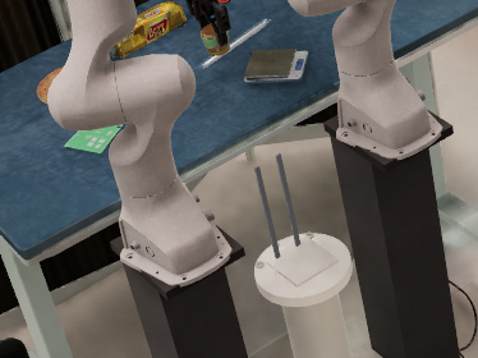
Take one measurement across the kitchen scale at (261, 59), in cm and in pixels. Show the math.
Real size: about 12.3 cm
Edge pixels: (247, 65), (305, 65)
Size in pixels = 305 - 247 = 58 px
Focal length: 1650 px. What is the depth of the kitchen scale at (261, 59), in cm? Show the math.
Depth = focal length * real size / size in pixels = 1650 * 12.3 / 58 = 349.9 cm
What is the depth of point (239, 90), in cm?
345.5
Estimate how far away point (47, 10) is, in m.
3.74
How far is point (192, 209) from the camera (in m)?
3.00
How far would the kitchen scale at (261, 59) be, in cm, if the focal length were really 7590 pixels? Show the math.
Depth = focal length * real size / size in pixels = 7590 * 12.3 / 58 = 1609.6 cm
